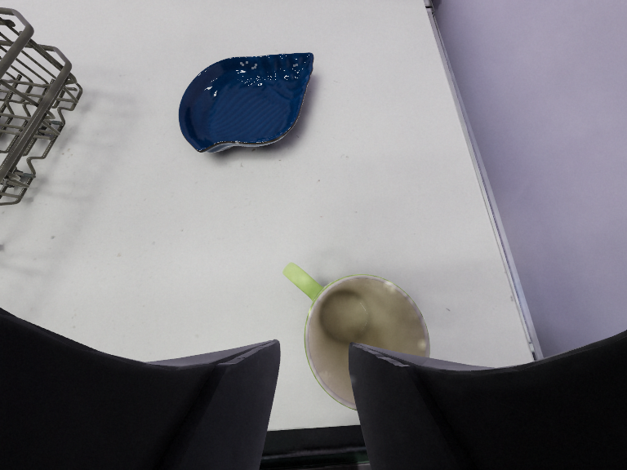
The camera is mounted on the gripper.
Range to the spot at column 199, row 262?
244 millimetres
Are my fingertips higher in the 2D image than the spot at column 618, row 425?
yes
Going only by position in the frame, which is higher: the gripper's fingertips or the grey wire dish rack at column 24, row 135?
the grey wire dish rack at column 24, row 135
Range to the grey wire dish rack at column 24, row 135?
213 millimetres
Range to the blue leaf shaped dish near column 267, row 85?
302 millimetres
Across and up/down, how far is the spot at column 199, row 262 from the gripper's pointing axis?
left by 144 millimetres, then down by 33 millimetres
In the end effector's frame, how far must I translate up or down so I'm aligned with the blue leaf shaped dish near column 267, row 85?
up by 204 millimetres
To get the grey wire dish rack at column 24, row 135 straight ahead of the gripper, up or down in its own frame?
up
